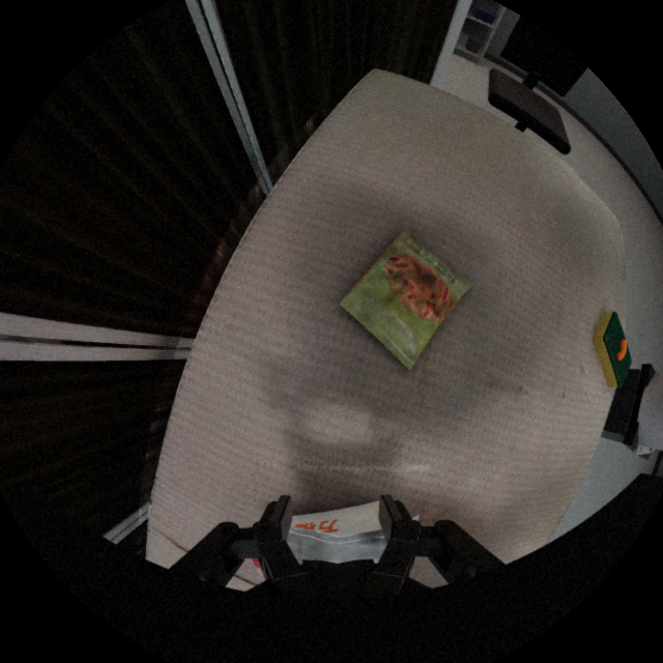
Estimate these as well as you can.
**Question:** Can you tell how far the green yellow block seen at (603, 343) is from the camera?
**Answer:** approximately 21.3 cm

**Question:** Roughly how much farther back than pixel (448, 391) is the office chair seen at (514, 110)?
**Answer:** approximately 34.2 cm

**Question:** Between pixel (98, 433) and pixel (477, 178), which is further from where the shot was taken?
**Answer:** pixel (98, 433)

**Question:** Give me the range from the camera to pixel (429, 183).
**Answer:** approximately 25.0 cm

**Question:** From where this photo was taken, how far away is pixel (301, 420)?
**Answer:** approximately 23.0 cm

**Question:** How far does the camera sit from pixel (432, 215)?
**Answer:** approximately 24.7 cm

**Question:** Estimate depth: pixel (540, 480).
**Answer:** approximately 22.0 cm

